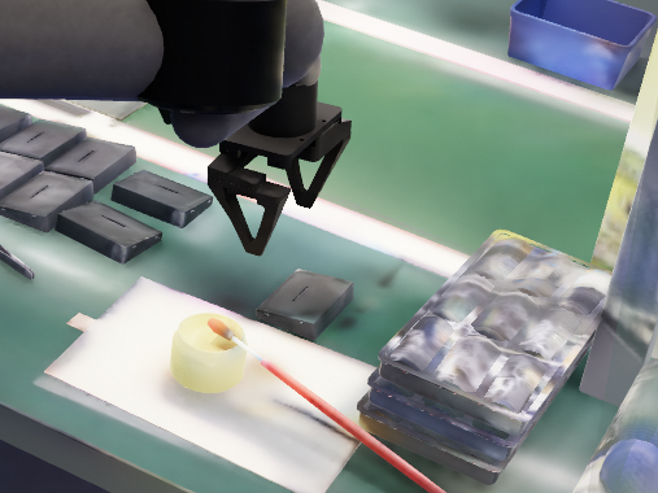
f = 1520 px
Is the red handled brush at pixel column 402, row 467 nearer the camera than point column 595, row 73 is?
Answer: yes
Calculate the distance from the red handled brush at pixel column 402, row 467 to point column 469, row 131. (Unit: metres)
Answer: 0.59m
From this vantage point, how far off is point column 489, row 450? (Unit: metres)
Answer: 1.13m
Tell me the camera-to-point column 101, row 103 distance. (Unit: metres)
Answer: 1.56m
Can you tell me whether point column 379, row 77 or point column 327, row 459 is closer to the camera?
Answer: point column 327, row 459
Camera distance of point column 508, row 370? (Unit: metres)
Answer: 1.14m
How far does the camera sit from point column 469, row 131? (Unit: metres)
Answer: 1.63m
